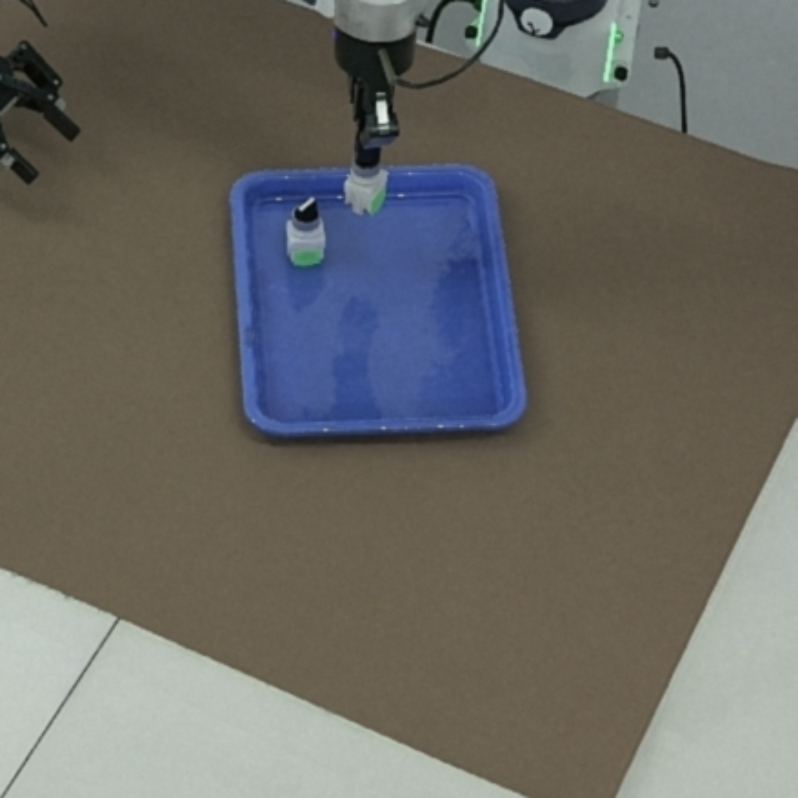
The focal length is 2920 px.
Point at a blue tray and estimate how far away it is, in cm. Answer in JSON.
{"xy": [331, 368], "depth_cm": 276.9}
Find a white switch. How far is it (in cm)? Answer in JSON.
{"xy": [360, 184], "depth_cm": 276.8}
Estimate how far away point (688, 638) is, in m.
2.56
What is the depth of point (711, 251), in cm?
287.2
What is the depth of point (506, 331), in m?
2.77
